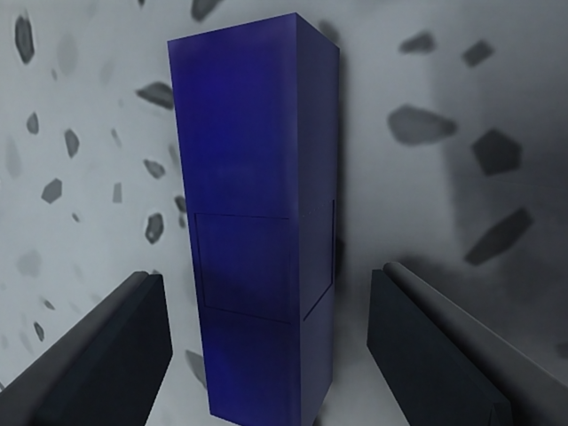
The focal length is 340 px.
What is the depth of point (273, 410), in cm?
9.2
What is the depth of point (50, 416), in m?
0.038
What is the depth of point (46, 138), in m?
0.145
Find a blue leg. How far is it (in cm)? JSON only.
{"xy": [270, 263], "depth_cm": 7.9}
